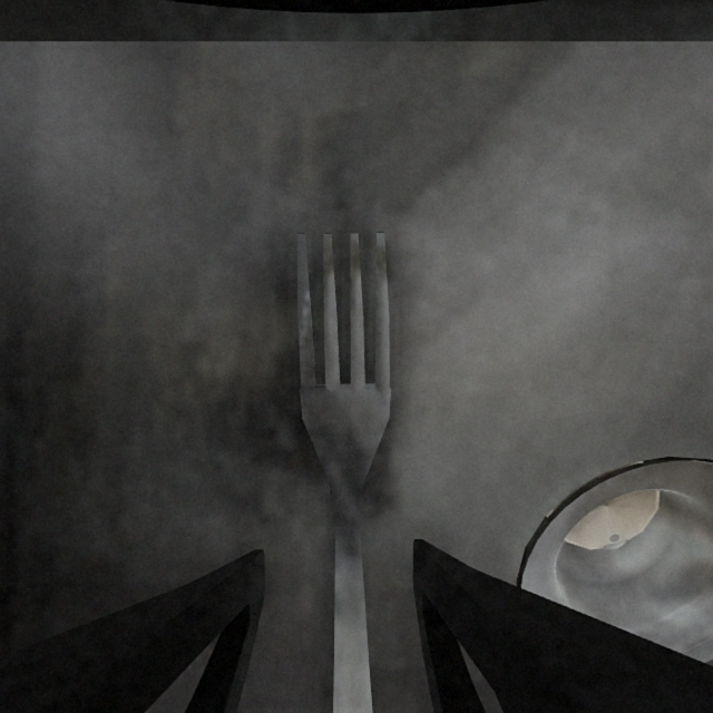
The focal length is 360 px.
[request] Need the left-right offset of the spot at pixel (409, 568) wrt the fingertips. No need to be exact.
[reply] 1 inch to the right
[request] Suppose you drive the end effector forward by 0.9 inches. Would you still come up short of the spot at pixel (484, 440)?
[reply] Nope
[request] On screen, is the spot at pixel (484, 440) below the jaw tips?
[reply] Nope
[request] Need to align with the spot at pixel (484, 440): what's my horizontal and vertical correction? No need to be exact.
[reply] 2 inches to the right; 1 inch up
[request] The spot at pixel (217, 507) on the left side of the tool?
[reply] Yep
